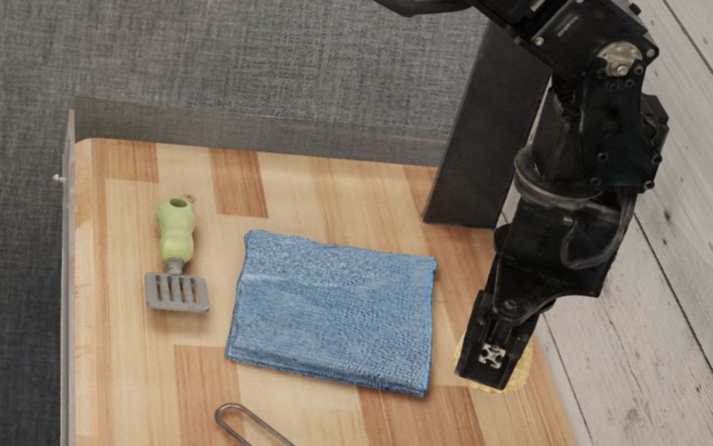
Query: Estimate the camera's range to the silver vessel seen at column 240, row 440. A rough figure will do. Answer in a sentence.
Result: The depth is 65 centimeters.
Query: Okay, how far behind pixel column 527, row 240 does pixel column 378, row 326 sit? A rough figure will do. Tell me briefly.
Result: Close to 15 centimeters.
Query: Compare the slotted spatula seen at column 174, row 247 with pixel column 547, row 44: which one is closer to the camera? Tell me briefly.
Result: Should be pixel column 547, row 44.
